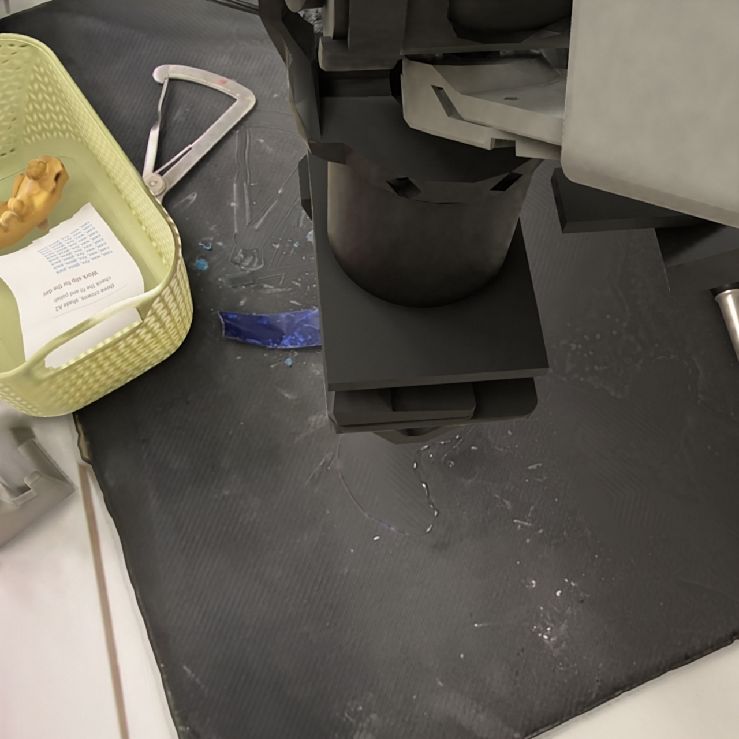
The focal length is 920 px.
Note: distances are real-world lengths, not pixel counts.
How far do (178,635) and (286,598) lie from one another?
53mm

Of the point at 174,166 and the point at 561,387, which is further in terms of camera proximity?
the point at 174,166

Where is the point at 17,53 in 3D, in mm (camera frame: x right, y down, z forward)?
(-181, -162, 473)

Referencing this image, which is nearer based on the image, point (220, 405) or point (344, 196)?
point (344, 196)

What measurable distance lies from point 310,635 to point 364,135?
28.6 cm

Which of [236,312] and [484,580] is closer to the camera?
[484,580]

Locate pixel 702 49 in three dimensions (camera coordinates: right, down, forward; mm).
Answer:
(45, -43, 124)

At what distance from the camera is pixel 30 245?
49.1cm

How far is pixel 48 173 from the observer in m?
0.493

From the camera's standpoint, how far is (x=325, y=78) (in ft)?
0.758

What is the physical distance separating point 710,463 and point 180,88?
369 mm

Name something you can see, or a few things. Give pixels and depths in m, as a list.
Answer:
- grey tool stand (52, 485): 0.444 m
- blue articulating paper strip (271, 328): 0.493 m
- metal caliper gauge (223, 85): 0.550 m
- yellow dental cast (29, 203): 0.489 m

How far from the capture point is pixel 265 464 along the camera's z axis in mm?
469

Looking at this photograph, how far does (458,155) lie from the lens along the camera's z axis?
0.220 m

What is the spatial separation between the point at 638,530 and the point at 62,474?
29.1 centimetres

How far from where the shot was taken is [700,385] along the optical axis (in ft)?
1.601

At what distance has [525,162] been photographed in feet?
0.722

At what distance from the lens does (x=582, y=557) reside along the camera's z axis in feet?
1.492
